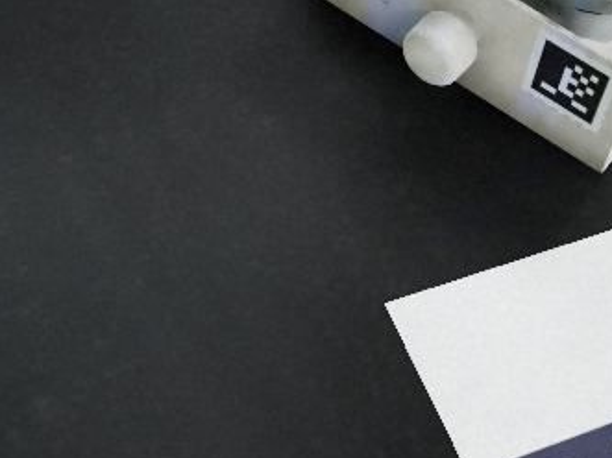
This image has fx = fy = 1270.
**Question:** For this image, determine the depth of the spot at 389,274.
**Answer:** about 34 centimeters

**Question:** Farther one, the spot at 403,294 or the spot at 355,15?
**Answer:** the spot at 355,15

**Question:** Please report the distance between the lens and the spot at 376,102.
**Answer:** about 37 centimeters

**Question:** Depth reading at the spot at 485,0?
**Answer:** about 35 centimeters

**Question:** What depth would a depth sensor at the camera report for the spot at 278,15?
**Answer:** about 39 centimeters

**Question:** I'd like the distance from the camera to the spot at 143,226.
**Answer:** about 35 centimeters

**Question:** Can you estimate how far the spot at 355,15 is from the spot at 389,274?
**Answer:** about 9 centimeters

